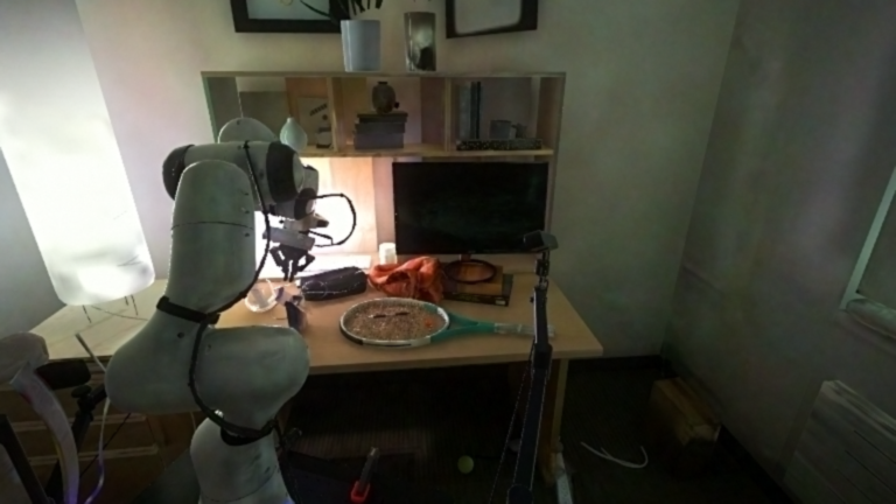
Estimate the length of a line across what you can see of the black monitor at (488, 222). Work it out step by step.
Physical size ≈ 52.8 cm
Edge pixels: (394, 222), (544, 222)
Size in pixels = 544 - 394 = 150 px
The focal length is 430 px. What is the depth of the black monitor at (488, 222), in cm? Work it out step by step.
Depth = focal length × physical size / size in pixels = 430 × 52.8 / 150 = 151.4 cm
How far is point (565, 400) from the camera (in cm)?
217.4
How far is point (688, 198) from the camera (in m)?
2.04
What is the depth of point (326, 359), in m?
1.24
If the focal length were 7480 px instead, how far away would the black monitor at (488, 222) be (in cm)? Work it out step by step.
Depth = focal length × physical size / size in pixels = 7480 × 52.8 / 150 = 2633.0 cm
